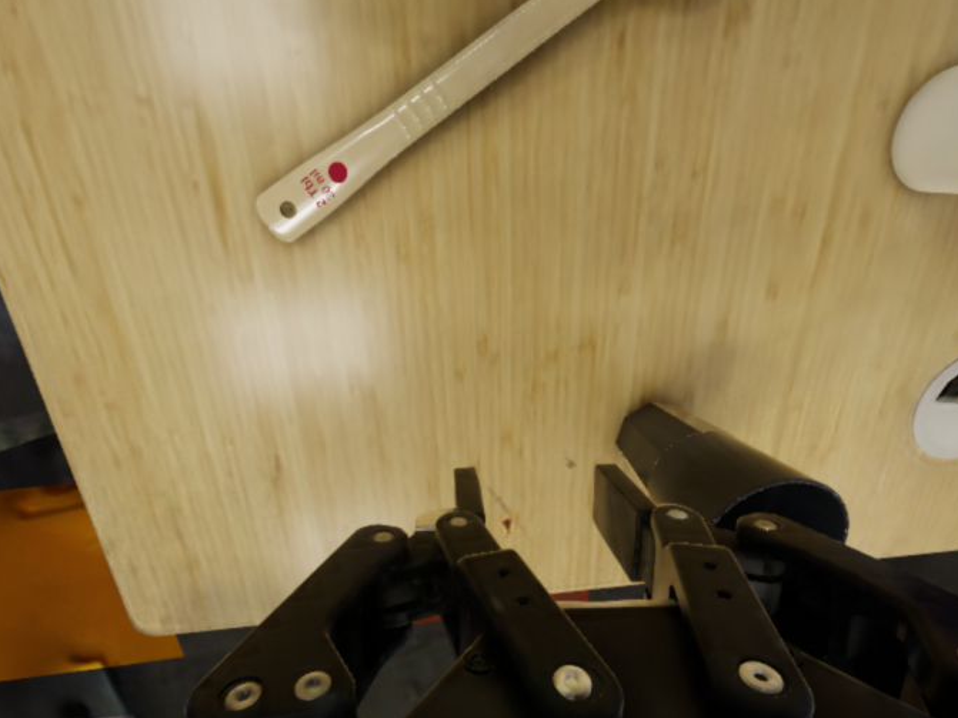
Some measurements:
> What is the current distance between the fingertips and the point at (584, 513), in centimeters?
23.4
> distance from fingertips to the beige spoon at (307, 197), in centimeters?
20.8
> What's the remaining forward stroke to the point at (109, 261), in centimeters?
14.3
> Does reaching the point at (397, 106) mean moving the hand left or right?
left
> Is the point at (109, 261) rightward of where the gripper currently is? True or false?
false
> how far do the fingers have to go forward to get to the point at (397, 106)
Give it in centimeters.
13.1
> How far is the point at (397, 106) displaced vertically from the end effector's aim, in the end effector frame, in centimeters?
up 15.7
